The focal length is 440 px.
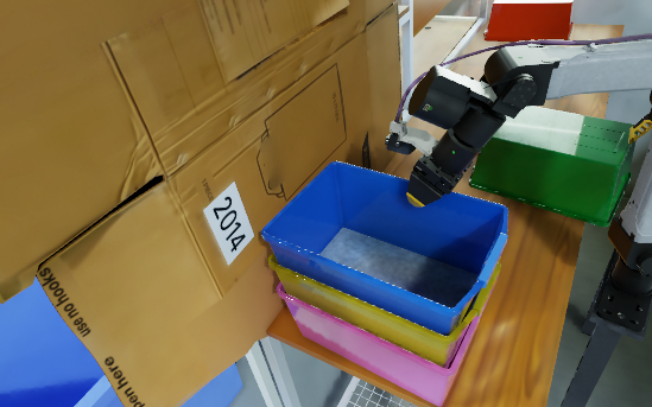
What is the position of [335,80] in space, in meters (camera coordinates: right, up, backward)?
(0.019, 0.251, -0.889)

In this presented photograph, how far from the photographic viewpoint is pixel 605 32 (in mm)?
1759

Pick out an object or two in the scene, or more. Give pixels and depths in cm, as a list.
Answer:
- pink plastic bin (440, 381): 64.8 cm
- red plastic bin (512, 19): 176.8 cm
- wire shelf (348, 394): 155.3 cm

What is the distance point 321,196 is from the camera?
2.608 ft

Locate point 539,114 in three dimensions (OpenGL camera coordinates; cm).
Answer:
(51.8, 21.6, -108.4)

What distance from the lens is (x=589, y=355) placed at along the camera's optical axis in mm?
974

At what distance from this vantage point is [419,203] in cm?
70.9

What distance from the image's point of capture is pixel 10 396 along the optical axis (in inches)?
58.18

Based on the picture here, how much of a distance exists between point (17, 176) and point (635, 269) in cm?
92.1

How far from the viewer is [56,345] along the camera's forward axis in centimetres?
158.6

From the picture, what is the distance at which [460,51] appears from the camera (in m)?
1.765

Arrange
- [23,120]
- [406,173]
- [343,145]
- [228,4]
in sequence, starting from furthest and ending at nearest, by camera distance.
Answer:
[406,173] > [343,145] > [228,4] > [23,120]

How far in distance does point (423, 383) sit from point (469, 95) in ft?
1.426

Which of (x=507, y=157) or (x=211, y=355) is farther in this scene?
(x=507, y=157)

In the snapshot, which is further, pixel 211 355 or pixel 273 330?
pixel 273 330

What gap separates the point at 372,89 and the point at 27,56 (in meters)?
0.752

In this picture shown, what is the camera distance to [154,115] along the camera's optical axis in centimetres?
54.7

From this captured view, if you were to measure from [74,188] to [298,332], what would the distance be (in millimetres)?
508
